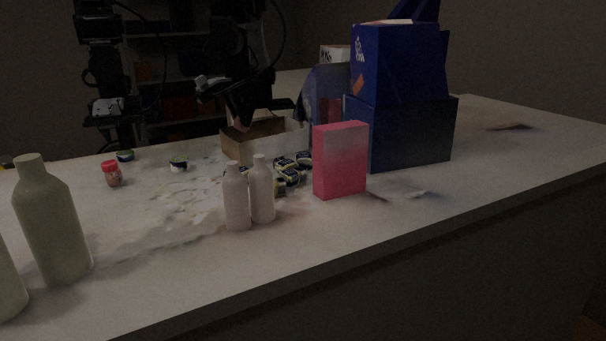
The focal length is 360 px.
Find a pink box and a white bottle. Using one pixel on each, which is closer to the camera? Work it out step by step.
Pink box: pixel (344, 174), depth ≈ 64.3 cm
White bottle: pixel (263, 189), depth ≈ 56.0 cm
Depths: 56.0 < 64.3
Closer: white bottle
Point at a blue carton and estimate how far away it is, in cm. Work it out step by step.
Pixel: (411, 58)
Edge pixels: (349, 65), (444, 61)
Apparent span = √((444 − 349)² + (65 − 61)²) = 95 px
True span ≈ 18.4 cm
Depth = focal length × true span ÷ apparent span = 360 × 18.4 ÷ 95 = 69.7 cm
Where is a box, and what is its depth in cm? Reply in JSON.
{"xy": [325, 110], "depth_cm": 84.2}
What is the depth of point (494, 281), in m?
0.798
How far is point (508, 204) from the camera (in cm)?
66.5
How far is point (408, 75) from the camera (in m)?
0.676
